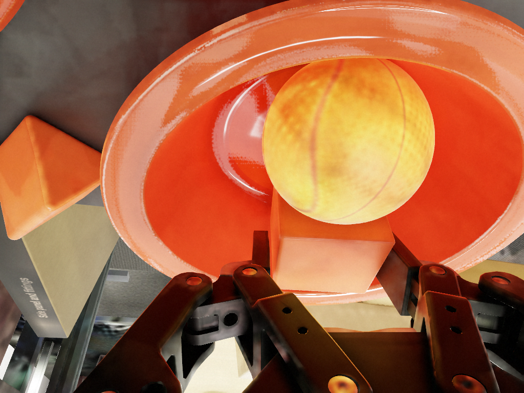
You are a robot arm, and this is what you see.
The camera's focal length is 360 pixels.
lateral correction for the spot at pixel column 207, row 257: left
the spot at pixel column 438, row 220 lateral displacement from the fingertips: right by 6.0 centimeters
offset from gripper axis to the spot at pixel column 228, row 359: left by 6.2 centimeters, down by 21.0 centimeters
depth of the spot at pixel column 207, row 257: 18.6 centimeters
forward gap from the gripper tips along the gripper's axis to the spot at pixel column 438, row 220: 0.8 centimeters
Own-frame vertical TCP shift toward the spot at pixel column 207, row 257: down
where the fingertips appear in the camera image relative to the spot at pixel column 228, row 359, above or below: above
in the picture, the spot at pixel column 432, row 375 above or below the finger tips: below
